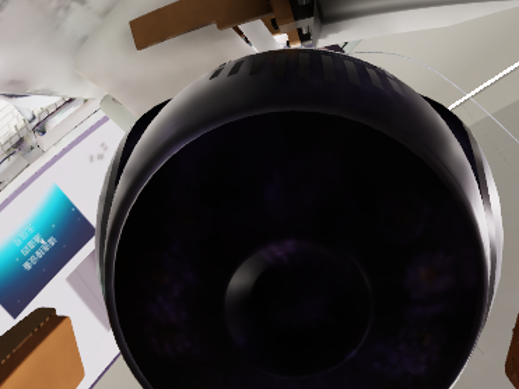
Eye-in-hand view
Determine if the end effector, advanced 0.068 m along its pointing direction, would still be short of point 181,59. Yes.
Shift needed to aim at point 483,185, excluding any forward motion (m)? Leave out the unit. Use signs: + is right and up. (0.038, 0.023)
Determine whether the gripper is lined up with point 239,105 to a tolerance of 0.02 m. No.
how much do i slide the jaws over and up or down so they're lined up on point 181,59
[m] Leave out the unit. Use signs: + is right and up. (-0.049, 0.061)
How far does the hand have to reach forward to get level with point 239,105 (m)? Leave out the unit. 0.011
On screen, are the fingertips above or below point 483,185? Below.
